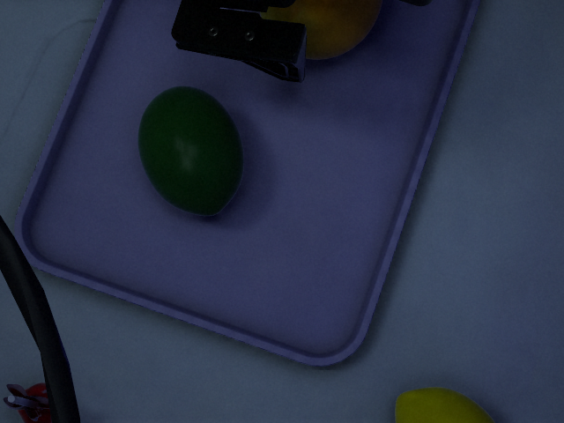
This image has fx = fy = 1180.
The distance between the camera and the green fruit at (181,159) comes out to 62.5 centimetres.
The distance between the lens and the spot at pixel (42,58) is 70.2 centimetres.
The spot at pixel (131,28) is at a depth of 70.2 centimetres.
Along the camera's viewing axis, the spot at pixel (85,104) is 69.2 centimetres out.
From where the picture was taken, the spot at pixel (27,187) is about 67.2 centimetres away.
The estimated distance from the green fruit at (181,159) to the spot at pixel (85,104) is 9.8 centimetres.
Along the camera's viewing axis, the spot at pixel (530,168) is 67.8 centimetres out.
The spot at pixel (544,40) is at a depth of 69.5 centimetres.
